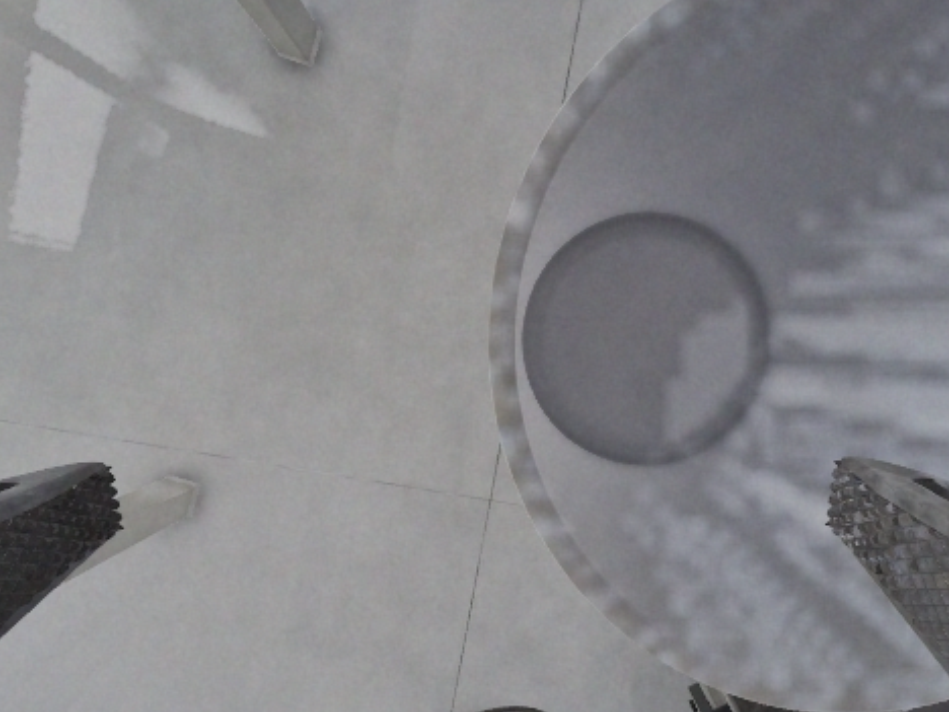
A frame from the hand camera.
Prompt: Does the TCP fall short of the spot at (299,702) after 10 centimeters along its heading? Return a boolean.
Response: True

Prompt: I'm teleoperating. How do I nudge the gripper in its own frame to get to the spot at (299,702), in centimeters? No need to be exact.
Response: 17 centimeters to the left, then 32 centimeters down, then 25 centimeters forward.

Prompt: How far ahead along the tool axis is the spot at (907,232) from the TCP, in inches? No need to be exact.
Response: 8 inches.

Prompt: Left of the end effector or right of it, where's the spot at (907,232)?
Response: Right.

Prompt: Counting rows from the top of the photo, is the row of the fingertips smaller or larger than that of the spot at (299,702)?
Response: Smaller.

